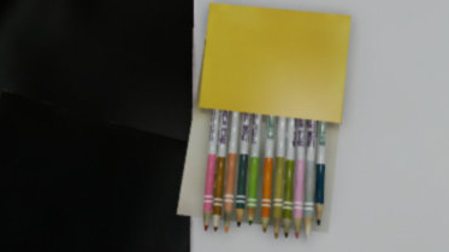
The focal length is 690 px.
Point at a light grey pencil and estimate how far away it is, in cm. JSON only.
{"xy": [308, 158], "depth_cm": 54.9}
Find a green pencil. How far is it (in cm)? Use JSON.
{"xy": [252, 185], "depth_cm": 54.6}
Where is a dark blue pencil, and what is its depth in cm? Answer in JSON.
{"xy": [323, 139], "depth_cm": 55.3}
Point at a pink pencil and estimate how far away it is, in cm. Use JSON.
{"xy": [297, 227], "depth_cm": 53.3}
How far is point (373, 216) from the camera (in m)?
0.538
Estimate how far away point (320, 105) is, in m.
0.560
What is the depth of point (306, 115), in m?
0.558
